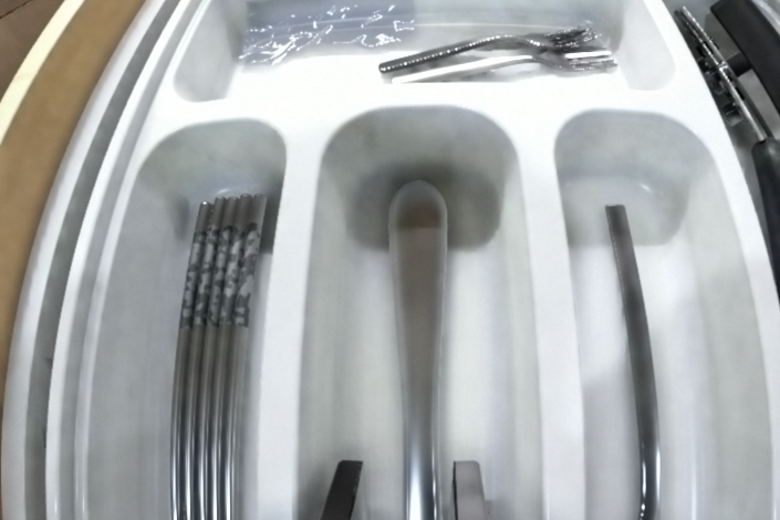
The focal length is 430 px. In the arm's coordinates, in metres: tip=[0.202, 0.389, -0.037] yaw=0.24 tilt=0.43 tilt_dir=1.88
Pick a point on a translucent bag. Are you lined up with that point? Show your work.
Translucent bag: pixel (321, 11)
Spot straight below the gripper: (408, 489)
Gap right in the image: about -0.043 m
Gap up in the image: about 0.191 m
Image right, in the arm's axes = (cos(yaw), sin(yaw)) = (cos(0.24), sin(0.24)) = (0.971, 0.238)
Image up, in the arm's axes = (-sin(yaw), cos(yaw)) = (-0.238, 0.971)
Move = gap right * image right + gap up * image up = -0.043 * (0.971, 0.238) + 0.191 * (-0.238, 0.971) = (-0.087, 0.175) m
New position = tip + move = (0.202, 0.389) + (-0.087, 0.175) = (0.115, 0.564) m
Length of the move = sqrt((-0.087)^2 + 0.175^2) = 0.195 m
Lined up (within 0.02 m)? 0.195 >= 0.02, so no
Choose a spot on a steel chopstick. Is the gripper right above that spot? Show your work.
Steel chopstick: pixel (208, 354)
Spot straight below the gripper: (408, 489)
Gap right in the image: about -0.064 m
Gap up in the image: about 0.036 m
Image right, in the arm's axes = (cos(yaw), sin(yaw)) = (cos(0.24), sin(0.24)) = (0.971, 0.238)
Image up, in the arm's axes = (-sin(yaw), cos(yaw)) = (-0.238, 0.971)
Move = gap right * image right + gap up * image up = -0.064 * (0.971, 0.238) + 0.036 * (-0.238, 0.971) = (-0.071, 0.020) m
New position = tip + move = (0.202, 0.389) + (-0.071, 0.020) = (0.131, 0.409) m
Length of the move = sqrt((-0.071)^2 + 0.020^2) = 0.074 m
Lined up (within 0.02 m)? 0.074 >= 0.02, so no
